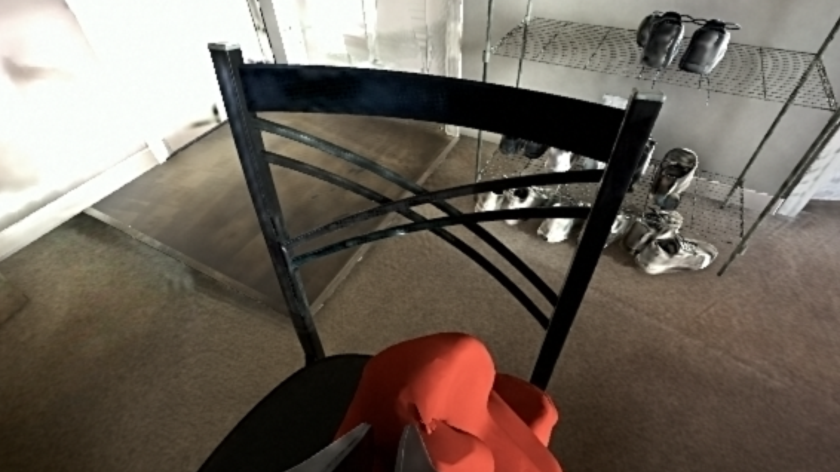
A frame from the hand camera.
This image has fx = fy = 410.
- From the jaws, how far left or right is the black chair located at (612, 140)? I need it in cm.
- My estimate is 17.6 cm to the right.
- How far should I advance the hand so its fingertips are level with the black chair? I need it in cm.
- Around 30.8 cm to go.
